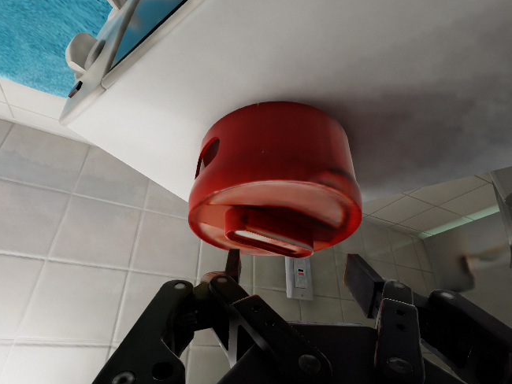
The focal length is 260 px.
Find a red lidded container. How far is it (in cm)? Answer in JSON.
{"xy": [301, 166], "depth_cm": 13.6}
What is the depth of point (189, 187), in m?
0.25
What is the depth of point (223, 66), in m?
0.14
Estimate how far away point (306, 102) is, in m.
0.16
